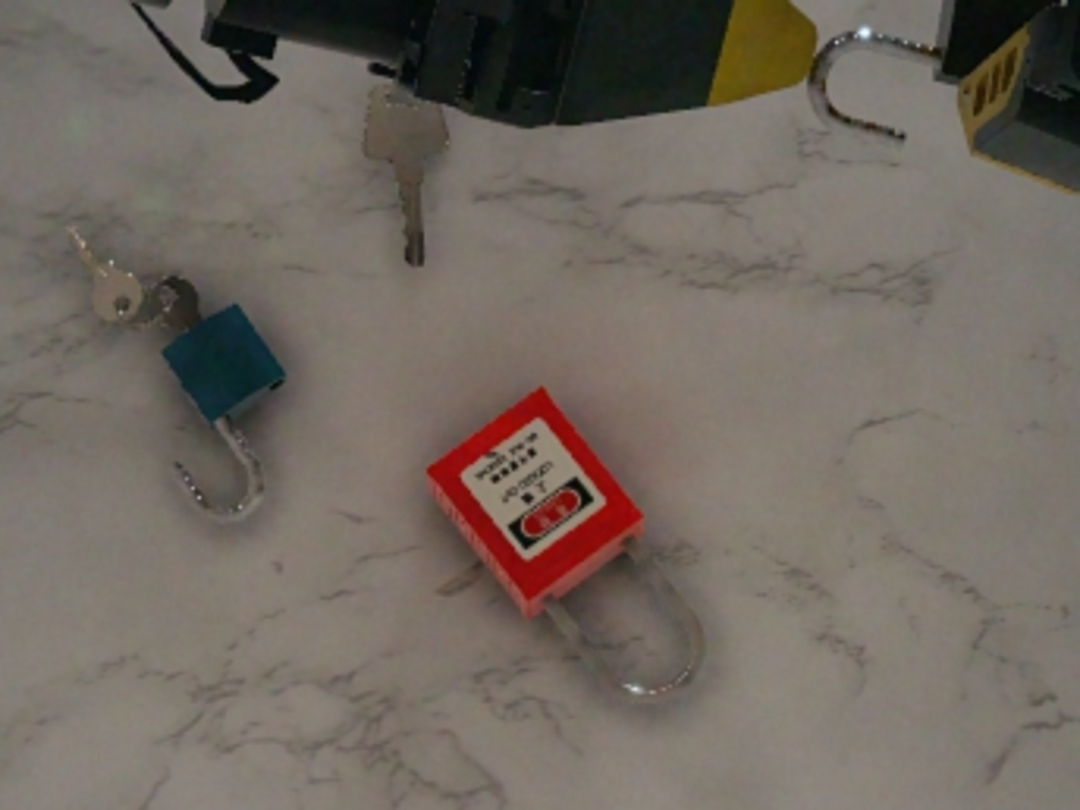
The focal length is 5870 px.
[INFO] approx. length of the red padlock at [547, 500] (m): 0.09
[INFO] the red padlock at [547, 500] - width (m): 0.04
[INFO] the key at [406, 142] range from camera (m): 1.58
